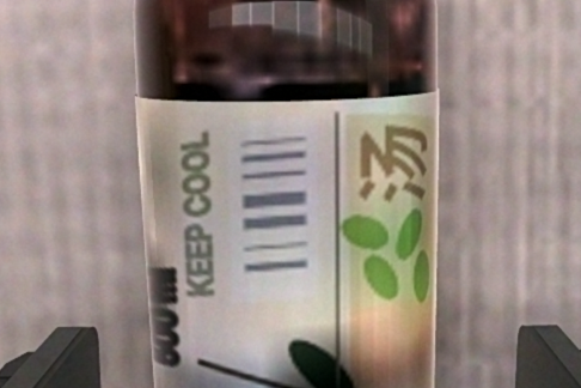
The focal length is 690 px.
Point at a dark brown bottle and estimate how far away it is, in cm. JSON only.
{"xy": [291, 181], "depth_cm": 12.1}
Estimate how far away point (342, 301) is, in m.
0.126
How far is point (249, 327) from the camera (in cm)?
12.6
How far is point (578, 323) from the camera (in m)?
0.194
